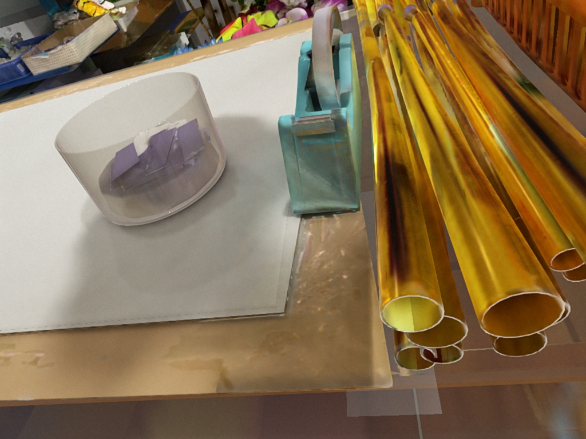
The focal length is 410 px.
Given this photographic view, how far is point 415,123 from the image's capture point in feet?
0.767

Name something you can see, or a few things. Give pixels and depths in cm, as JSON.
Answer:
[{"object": "tan rectangular sheet", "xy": [335, 317], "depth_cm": 22.5}, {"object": "gold roll", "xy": [551, 143], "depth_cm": 17.4}, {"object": "clear plastic tub", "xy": [167, 123], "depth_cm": 29.8}, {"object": "light blue tape dispenser", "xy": [313, 172], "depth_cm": 27.0}, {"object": "orange plastic rack", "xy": [565, 11], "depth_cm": 25.3}]

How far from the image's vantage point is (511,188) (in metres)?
0.191

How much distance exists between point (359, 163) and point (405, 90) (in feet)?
0.210

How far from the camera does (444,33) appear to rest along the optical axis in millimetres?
333

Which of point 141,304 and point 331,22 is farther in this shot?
point 331,22

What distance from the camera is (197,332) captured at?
24.4 centimetres

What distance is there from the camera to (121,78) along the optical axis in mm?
692

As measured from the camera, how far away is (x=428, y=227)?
0.622ft

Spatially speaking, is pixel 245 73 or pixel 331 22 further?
pixel 245 73

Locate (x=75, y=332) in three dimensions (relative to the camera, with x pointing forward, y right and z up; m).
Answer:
(0.273, -0.147, -0.077)

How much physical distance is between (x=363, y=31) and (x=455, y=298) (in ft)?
0.971

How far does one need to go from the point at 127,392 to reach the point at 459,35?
12.91 inches

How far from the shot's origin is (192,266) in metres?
0.285

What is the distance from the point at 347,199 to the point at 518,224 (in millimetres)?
115

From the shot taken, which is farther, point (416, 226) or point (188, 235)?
point (188, 235)

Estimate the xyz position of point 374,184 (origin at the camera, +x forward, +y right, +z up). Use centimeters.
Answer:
(25.9, 5.2, 2.2)

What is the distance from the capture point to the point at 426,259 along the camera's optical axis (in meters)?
0.144
